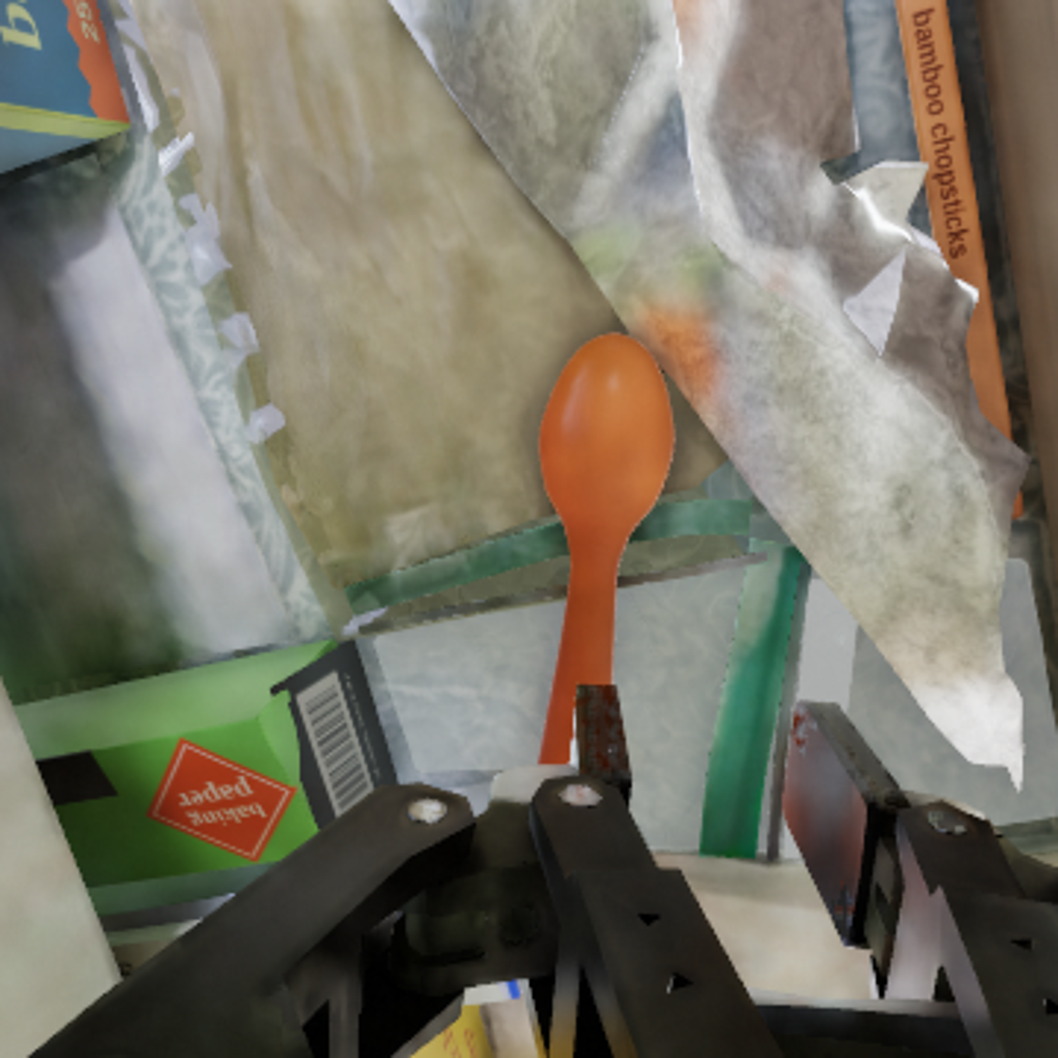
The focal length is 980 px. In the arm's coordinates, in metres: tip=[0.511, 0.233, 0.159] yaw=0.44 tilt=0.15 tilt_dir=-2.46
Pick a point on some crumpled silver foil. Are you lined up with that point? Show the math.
Crumpled silver foil: pixel (833, 351)
Going straight down, the gripper lands at: (699, 582)
Error right in the image ≈ 0.020 m
Error up in the image ≈ 0.064 m
Image right, in the arm's axes = (cos(yaw), sin(yaw)) = (cos(0.44), sin(0.44)) = (0.905, 0.426)
Image up, in the arm's axes = (-sin(yaw), cos(yaw)) = (-0.426, 0.905)
Move = error right × image right + error up × image up = 0.020 × (0.905, 0.426) + 0.064 × (-0.426, 0.905) = (-0.009, 0.066) m
Target = tip + move = (0.511, 0.233) + (-0.009, 0.066) = (0.502, 0.299) m
Length of the move = √((-0.009)² + 0.066²) = 0.067 m
Lined up (within 0.02 m)? 0.067 ≥ 0.02, so no
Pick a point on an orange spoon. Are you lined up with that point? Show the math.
Orange spoon: pixel (592, 465)
Going straight down, the gripper lands at: (699, 582)
Error right in the image ≈ -0.030 m
Error up in the image ≈ 0.032 m
Image right, in the arm's axes = (cos(yaw), sin(yaw)) = (cos(0.44), sin(0.44)) = (0.905, 0.426)
Image up, in the arm's axes = (-sin(yaw), cos(yaw)) = (-0.426, 0.905)
Move = error right × image right + error up × image up = -0.030 × (0.905, 0.426) + 0.032 × (-0.426, 0.905) = (-0.041, 0.016) m
Target = tip + move = (0.511, 0.233) + (-0.041, 0.016) = (0.470, 0.249) m
Length of the move = √((-0.041)² + 0.016²) = 0.044 m
Lined up (within 0.02 m)? 0.044 ≥ 0.02, so no
